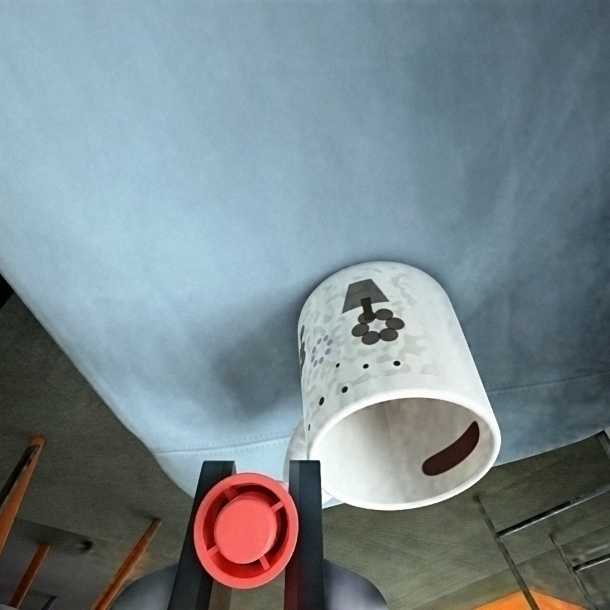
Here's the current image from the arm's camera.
Prompt: How far into the scene is the white mug at pixel (397, 327), counting from the camera?
Response: roughly 211 mm

Prompt: How far into the scene is the chair at pixel (561, 508), counting from the camera?
Response: roughly 1359 mm

Prompt: How far into the scene is the surface at (262, 314), counting from the camera?
Response: roughly 283 mm

Prompt: How far into the scene is the surface at (95, 246), counting from the camera?
Response: roughly 250 mm

Prompt: How far into the scene is the surface at (578, 292), counting from the camera?
Response: roughly 274 mm

Prompt: How far into the scene is the surface at (257, 56), counting from the camera?
Response: roughly 193 mm

Prompt: Could you work out the distance between the white mug at pixel (397, 327) and the surface at (382, 361)?
Response: roughly 24 mm

Prompt: I want to know how far the surface at (257, 246) is from the camera.
Response: roughly 254 mm

